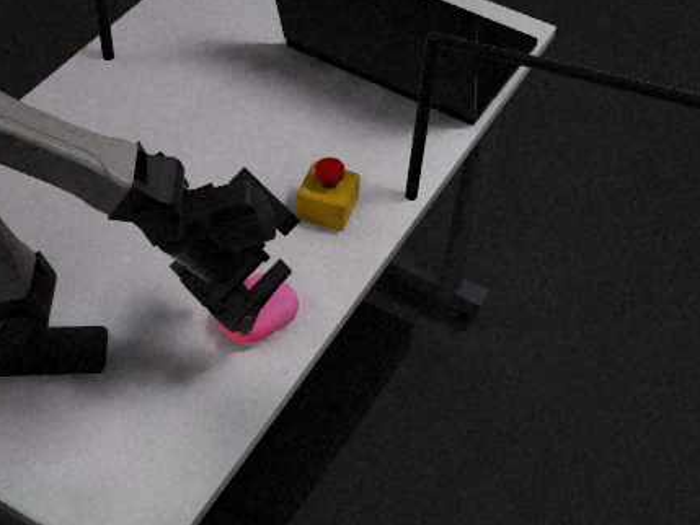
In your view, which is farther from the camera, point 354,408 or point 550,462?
point 550,462

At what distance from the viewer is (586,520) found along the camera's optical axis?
6.766 ft

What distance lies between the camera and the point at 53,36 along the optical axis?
9.513 ft

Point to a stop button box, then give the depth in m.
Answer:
[327, 183], 1.449 m

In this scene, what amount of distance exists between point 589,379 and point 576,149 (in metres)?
0.707

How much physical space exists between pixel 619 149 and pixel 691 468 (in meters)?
0.919

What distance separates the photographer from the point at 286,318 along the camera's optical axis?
1.360 m

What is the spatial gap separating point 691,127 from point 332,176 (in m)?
1.666

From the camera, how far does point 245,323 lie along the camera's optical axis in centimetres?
130.0

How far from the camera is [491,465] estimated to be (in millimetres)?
2129

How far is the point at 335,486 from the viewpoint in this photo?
6.825 ft

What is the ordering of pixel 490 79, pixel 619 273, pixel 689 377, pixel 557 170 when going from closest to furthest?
pixel 490 79, pixel 689 377, pixel 619 273, pixel 557 170

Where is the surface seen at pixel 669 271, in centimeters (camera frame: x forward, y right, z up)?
(248.6, 73.6, -2.1)

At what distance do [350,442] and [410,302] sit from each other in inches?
15.04

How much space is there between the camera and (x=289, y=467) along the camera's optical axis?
72.46 inches

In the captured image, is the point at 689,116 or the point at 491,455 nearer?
the point at 491,455

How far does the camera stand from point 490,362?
2290mm

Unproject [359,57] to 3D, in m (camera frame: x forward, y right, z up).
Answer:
(1.659, 0.015, 0.313)
